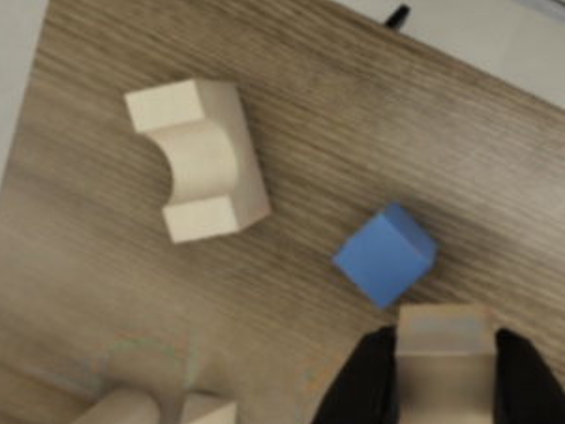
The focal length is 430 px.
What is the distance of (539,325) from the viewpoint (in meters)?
0.178

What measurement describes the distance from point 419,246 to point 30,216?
0.633 feet

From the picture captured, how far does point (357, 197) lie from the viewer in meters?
0.201

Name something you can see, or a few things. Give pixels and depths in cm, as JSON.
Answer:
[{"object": "blue wooden cube", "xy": [372, 252], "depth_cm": 17.3}, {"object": "wooden arch block", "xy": [226, 188], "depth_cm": 19.7}]

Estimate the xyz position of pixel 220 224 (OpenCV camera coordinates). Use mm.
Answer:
(-19, 5, 195)

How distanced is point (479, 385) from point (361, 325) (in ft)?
0.325

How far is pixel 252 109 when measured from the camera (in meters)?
0.212

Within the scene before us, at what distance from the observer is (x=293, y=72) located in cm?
20.0

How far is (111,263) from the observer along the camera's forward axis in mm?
259

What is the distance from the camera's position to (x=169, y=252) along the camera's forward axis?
9.64 inches

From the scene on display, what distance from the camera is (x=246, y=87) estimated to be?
0.210 m

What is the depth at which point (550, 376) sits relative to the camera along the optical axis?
3.88 inches

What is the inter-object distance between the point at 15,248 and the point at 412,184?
0.653 ft

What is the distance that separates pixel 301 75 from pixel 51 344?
0.629ft

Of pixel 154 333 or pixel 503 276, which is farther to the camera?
pixel 154 333

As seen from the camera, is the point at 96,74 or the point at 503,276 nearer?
the point at 503,276

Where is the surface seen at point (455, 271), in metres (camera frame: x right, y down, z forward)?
(0.081, 0.028, 0.189)
